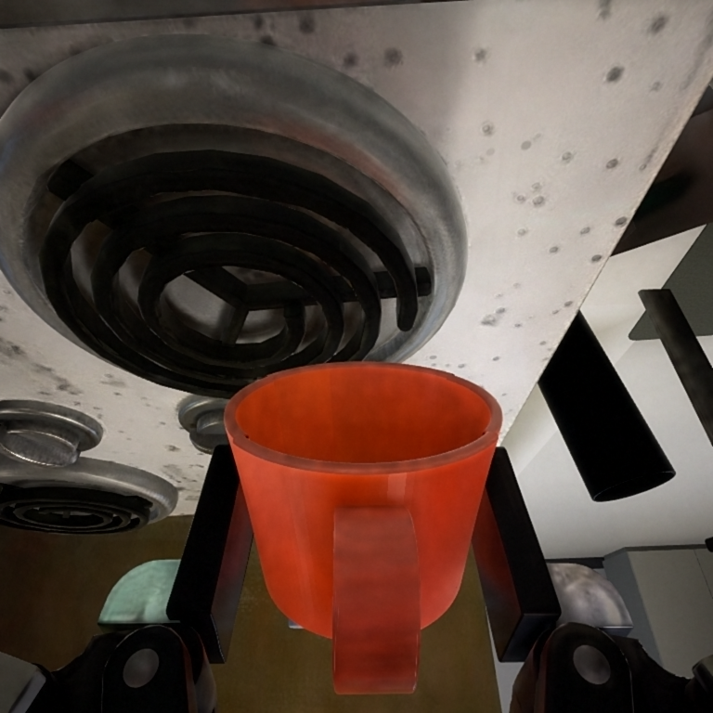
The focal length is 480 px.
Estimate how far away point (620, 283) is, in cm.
103.0
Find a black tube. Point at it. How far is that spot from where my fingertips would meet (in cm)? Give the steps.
Where the fingertips would meet: pixel (362, 454), depth ≈ 11.3 cm
Black tube: pixel (613, 453), depth ≈ 64.8 cm
Ahead = object depth − fingertip depth = 64.8 − 11.3 = 53.5 cm
Right of the fingertips ≈ 34.5 cm
Down from the fingertips ≈ 10.8 cm
Straight-line distance = √(ahead² + right² + down²) = √(53.5² + 34.5² + 10.8²) = 64.6 cm
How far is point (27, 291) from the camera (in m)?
0.136
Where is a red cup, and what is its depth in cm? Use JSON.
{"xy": [312, 438], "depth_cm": 12.5}
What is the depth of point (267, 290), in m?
0.143
